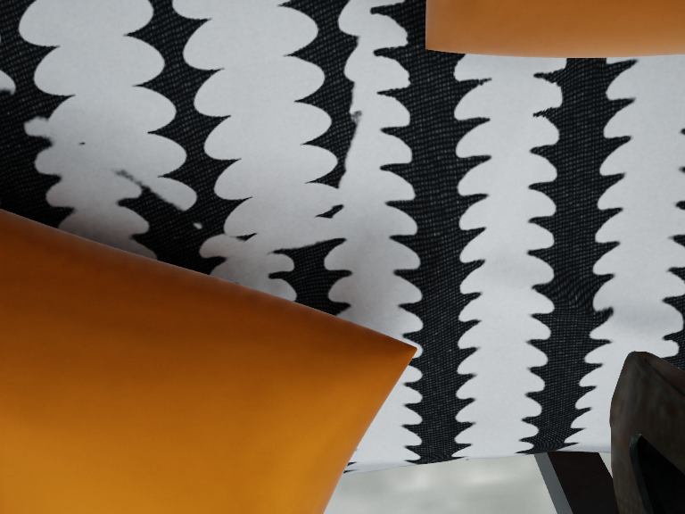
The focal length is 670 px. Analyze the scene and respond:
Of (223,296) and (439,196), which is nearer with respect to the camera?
(223,296)

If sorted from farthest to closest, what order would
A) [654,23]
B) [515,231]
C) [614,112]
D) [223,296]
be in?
1. [515,231]
2. [614,112]
3. [223,296]
4. [654,23]

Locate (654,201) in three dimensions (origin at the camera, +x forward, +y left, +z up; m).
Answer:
(0.318, -0.149, 0.027)

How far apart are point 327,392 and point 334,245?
0.087m

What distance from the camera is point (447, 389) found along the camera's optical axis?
0.366 m

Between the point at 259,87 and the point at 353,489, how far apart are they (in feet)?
2.289

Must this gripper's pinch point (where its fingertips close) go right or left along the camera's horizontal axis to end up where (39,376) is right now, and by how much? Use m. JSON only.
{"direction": "left", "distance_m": 0.106}

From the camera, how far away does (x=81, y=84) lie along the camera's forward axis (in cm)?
29.3

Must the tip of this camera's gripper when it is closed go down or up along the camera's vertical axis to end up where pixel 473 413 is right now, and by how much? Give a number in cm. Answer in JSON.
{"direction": "down", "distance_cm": 6.7}

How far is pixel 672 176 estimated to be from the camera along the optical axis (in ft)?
1.025

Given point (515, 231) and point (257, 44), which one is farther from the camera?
point (515, 231)

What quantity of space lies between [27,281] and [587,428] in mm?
308

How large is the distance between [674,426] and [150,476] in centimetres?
21.6

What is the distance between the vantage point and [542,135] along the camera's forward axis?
0.305 m

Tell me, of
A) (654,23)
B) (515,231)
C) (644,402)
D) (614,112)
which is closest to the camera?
(644,402)

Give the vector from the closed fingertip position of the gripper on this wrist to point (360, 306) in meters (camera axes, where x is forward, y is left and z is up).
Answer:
(0.239, -0.016, -0.004)

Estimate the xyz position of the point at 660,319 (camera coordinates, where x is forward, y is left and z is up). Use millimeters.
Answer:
(341, -163, -32)

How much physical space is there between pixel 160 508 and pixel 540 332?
0.204m

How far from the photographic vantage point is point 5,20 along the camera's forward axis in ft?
0.928

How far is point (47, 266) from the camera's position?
265mm

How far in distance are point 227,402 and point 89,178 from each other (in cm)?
12.7

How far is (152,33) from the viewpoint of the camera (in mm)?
285

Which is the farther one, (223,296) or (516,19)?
(223,296)

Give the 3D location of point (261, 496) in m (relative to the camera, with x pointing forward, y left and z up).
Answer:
(0.270, 0.033, -0.097)

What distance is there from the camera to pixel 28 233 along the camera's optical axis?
0.908ft

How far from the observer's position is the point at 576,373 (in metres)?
0.360

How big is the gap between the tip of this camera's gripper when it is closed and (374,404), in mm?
190
